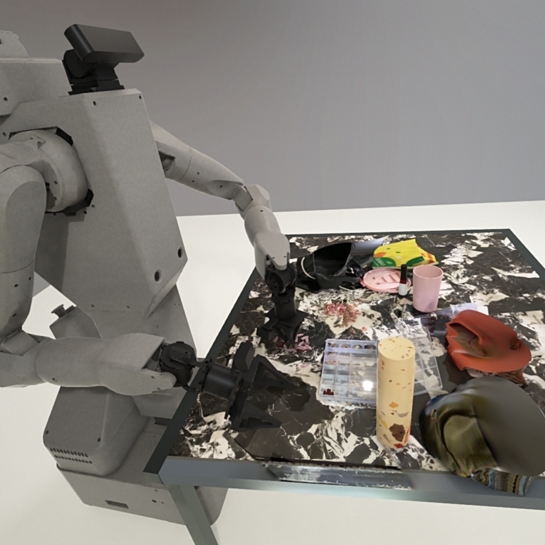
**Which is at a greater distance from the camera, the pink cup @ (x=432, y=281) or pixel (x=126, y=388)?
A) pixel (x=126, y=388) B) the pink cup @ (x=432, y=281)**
B)

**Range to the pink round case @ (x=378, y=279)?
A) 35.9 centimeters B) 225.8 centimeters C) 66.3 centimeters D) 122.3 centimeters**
D)

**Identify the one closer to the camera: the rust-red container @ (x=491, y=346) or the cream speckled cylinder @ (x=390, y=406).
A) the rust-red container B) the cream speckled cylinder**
B)

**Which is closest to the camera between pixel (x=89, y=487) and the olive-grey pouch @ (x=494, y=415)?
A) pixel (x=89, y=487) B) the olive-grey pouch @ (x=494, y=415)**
B)

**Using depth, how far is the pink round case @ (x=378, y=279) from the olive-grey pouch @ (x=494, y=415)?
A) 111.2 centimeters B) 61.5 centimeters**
B)

